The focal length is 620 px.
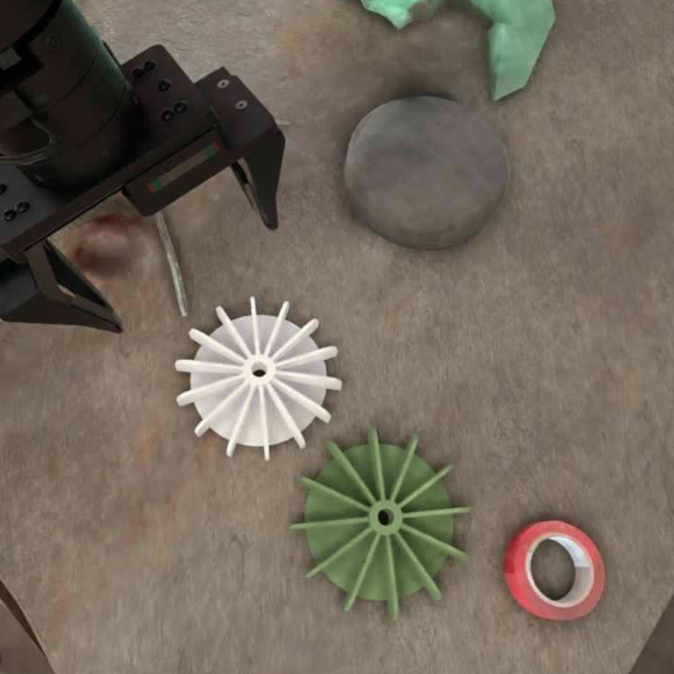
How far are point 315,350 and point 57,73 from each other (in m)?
0.24

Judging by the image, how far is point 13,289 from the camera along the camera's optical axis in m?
0.27

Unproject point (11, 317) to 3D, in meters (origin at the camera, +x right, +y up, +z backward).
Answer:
(-0.139, 0.008, -0.265)

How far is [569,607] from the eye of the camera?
1.185ft

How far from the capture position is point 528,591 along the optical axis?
0.36 metres

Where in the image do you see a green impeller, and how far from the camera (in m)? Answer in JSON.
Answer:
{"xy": [419, 511], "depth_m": 0.367}

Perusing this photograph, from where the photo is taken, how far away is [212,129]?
0.25 metres

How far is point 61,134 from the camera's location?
0.746 ft

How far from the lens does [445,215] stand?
1.379 feet

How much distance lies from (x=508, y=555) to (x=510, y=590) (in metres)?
0.02

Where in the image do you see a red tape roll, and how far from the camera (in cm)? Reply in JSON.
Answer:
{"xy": [589, 583], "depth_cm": 36.7}

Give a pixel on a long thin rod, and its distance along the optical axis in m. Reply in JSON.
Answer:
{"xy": [176, 277], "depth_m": 0.415}

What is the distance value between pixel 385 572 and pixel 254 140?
25.4cm

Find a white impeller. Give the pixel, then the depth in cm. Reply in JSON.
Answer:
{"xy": [251, 409], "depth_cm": 38.8}

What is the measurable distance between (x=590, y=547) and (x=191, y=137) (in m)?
0.32

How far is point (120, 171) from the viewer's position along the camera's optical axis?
0.24m

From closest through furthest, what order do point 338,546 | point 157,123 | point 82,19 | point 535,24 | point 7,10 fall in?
point 7,10, point 82,19, point 157,123, point 338,546, point 535,24

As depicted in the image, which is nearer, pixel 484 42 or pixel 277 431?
pixel 277 431

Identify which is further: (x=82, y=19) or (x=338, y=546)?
(x=338, y=546)

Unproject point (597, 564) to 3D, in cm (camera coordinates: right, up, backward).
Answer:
(15.6, -13.7, -37.1)

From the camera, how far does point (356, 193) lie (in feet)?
1.42
